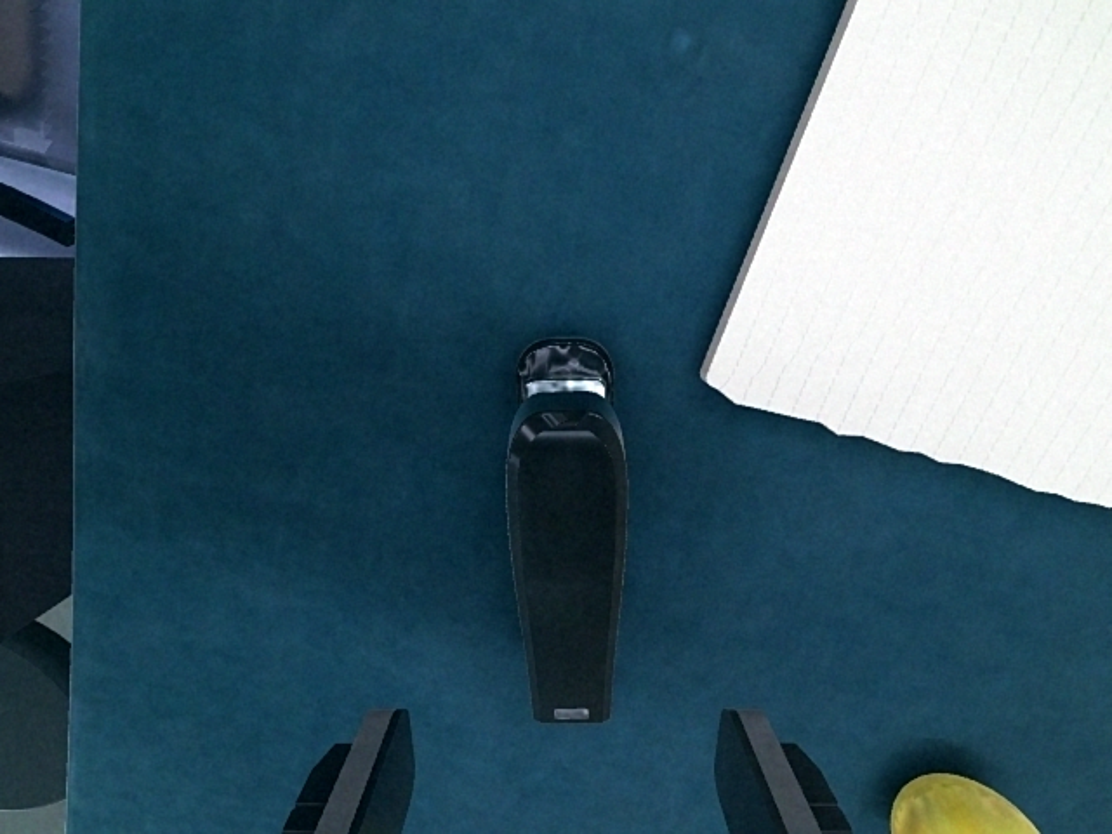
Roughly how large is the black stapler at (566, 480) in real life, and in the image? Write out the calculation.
Actual size ~ 12.3 cm
Edge pixels: (566, 337), (566, 724)
Size in the image = 724 - 337 = 387 px
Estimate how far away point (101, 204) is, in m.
0.145
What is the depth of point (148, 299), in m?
0.153
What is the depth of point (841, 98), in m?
0.126
